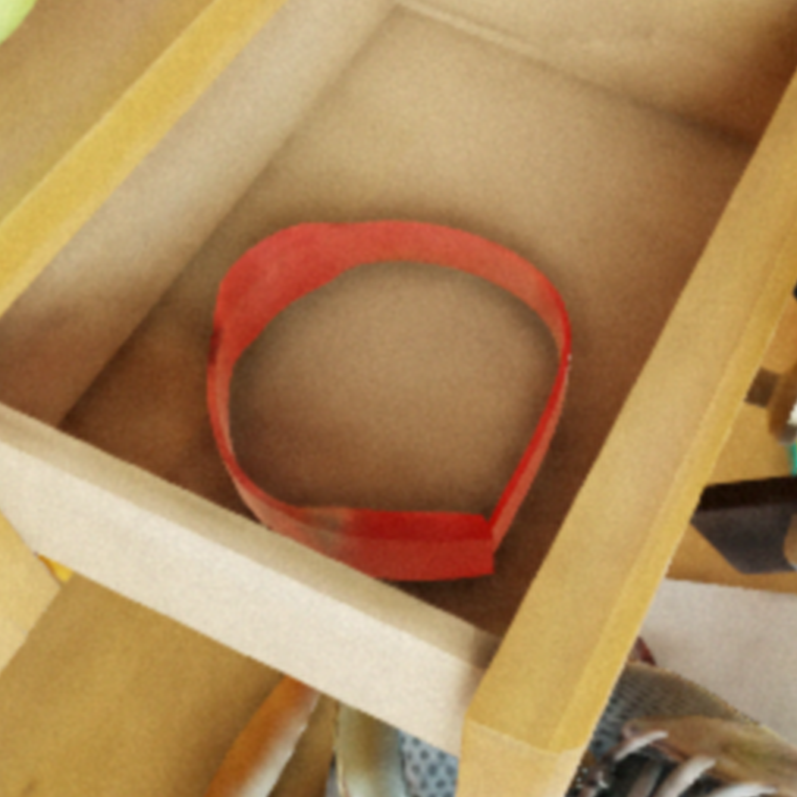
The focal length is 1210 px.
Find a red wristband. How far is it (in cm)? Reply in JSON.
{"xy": [337, 534], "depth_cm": 24.8}
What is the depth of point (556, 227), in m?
0.320
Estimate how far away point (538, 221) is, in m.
0.320
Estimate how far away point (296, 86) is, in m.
0.317
